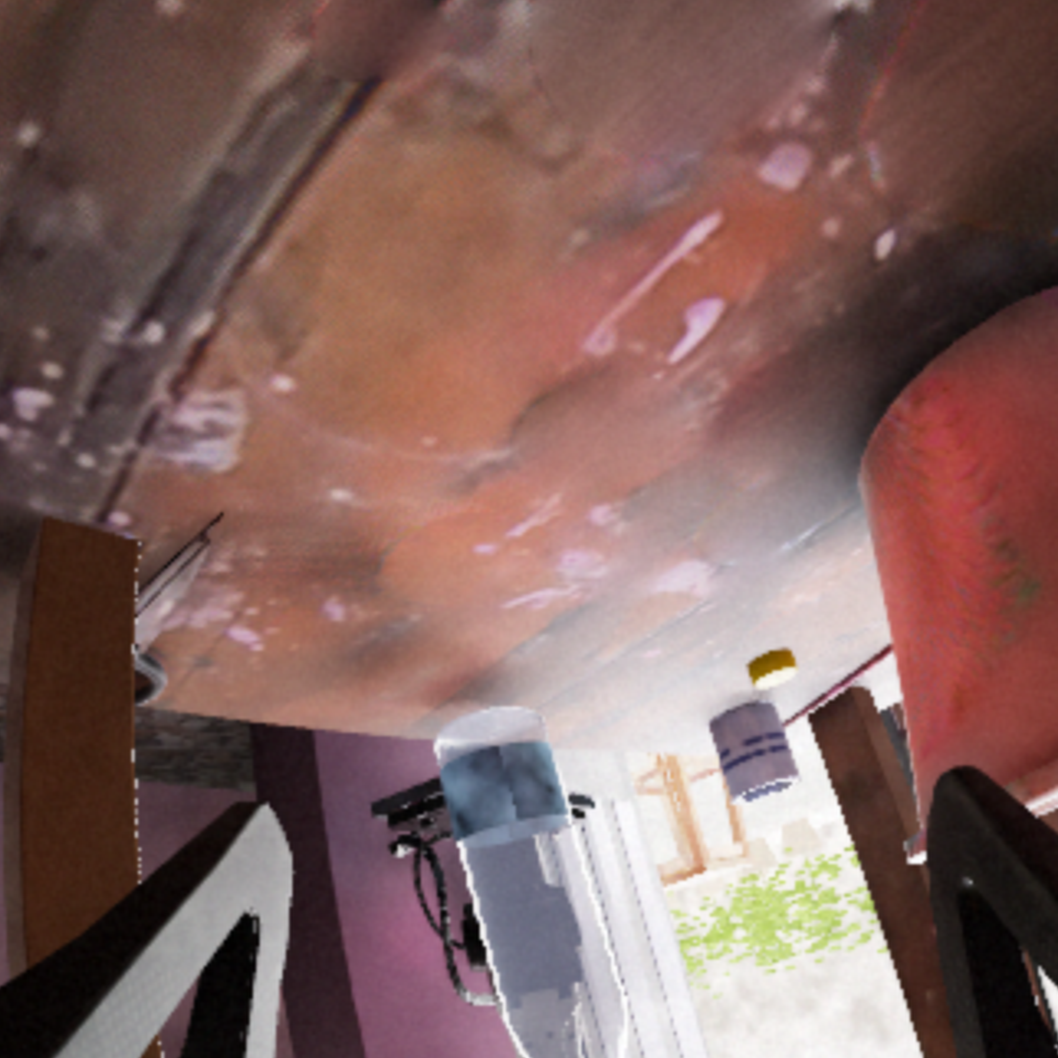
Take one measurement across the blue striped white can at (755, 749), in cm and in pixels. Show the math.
Actual span ≈ 5.2 cm
Opposite edges: (720, 762), (787, 739)
Span in pixels = √((787 - 720)² + (762 - 739)²) = 71 px
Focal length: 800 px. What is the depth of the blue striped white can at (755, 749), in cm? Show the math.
Depth = focal length · actual span / span in pixels = 800 · 5.2 / 71 = 58.6 cm
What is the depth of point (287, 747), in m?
1.859
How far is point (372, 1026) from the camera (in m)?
1.452
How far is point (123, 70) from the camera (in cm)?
12.2
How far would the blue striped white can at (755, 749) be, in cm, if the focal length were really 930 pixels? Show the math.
Depth = focal length · actual span / span in pixels = 930 · 5.2 / 71 = 68.1 cm
